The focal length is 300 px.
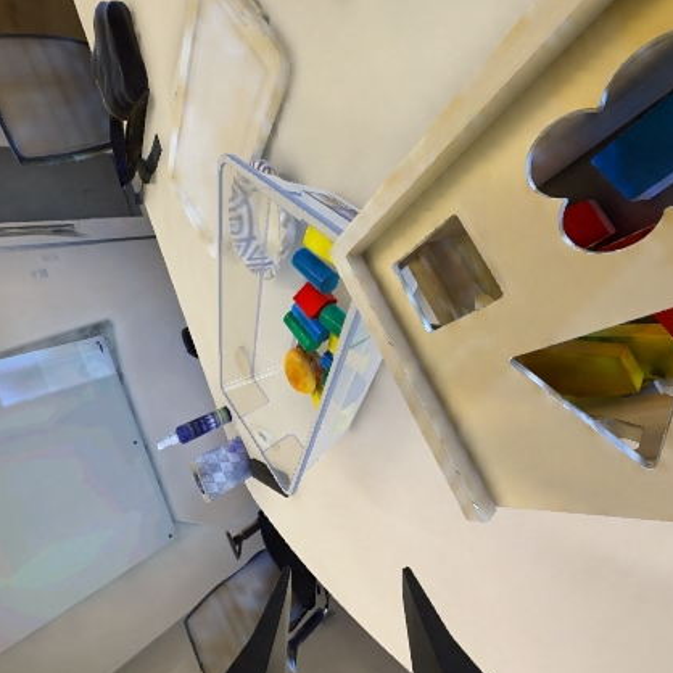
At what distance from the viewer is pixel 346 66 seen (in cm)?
27.3

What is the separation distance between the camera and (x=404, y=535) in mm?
409

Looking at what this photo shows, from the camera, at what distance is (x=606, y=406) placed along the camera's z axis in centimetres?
15.2

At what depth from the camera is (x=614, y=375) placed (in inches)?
5.80

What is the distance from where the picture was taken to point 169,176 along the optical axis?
55.5cm

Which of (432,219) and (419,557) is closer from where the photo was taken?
(432,219)

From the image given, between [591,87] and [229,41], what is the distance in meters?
0.451

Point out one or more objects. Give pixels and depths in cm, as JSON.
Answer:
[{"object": "blue block", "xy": [651, 155], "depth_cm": 11.3}, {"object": "white flat tray", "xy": [222, 66], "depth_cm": 37.9}]

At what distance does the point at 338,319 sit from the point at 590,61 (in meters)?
0.276

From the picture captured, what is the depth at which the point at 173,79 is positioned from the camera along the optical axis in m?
0.541

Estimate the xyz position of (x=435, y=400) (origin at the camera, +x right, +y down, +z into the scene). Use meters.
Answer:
(0.045, 0.029, 0.137)

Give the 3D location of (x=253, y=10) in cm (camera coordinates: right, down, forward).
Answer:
(-9.1, -35.7, 32.6)

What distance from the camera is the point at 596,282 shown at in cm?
8.6

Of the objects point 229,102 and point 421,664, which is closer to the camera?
point 421,664

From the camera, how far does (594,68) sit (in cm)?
7.5

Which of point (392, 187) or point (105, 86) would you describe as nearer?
point (392, 187)

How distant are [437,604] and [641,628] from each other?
0.240 m

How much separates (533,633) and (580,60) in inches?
17.44
